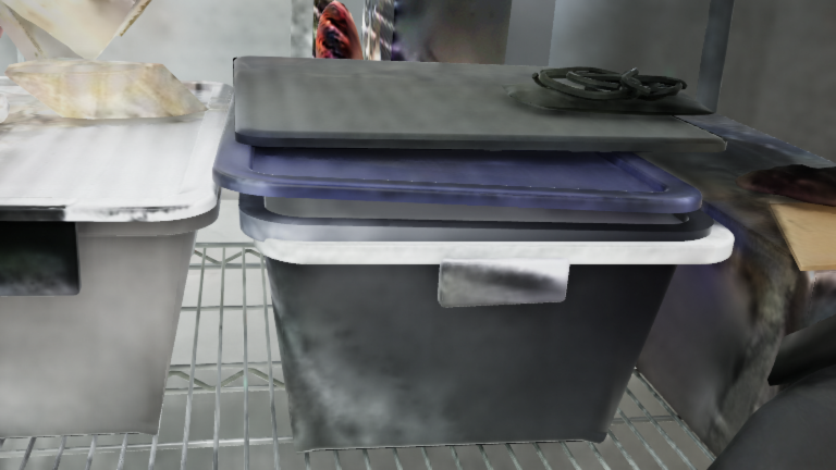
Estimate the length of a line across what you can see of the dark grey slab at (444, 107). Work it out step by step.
True size ≈ 34.5 cm
Opposite edges: (234, 100), (673, 115)
Size in the image = √((673 - 234)² + (115 - 100)²) = 439 px
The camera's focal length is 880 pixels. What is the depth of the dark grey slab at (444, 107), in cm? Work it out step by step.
Distance = focal length · true size / size in the image = 880 · 34.5 / 439 = 69.2 cm
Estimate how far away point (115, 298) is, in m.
0.538
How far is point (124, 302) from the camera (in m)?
0.541
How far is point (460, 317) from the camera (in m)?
0.549
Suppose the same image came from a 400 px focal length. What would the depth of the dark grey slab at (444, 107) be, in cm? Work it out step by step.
Distance = focal length · true size / size in the image = 400 · 34.5 / 439 = 31.4 cm
